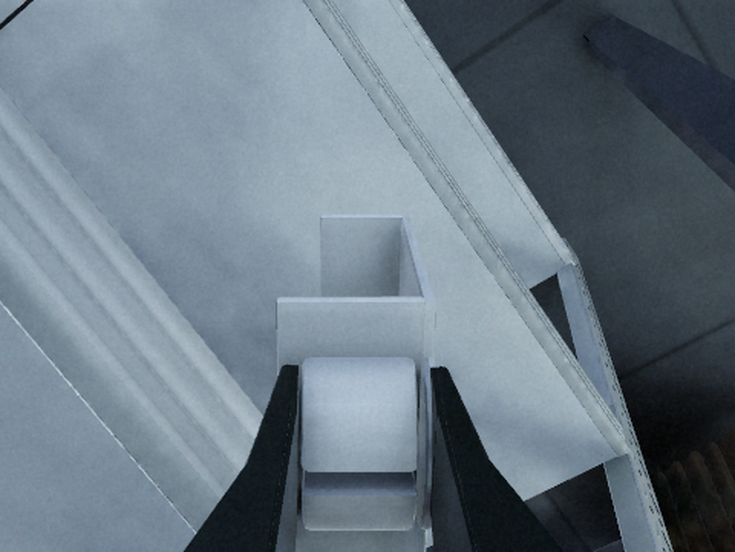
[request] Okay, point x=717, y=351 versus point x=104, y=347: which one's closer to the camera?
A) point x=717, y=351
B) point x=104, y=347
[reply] B
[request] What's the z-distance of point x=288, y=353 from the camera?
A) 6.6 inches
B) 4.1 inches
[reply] A
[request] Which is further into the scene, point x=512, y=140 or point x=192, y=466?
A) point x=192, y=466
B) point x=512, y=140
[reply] B
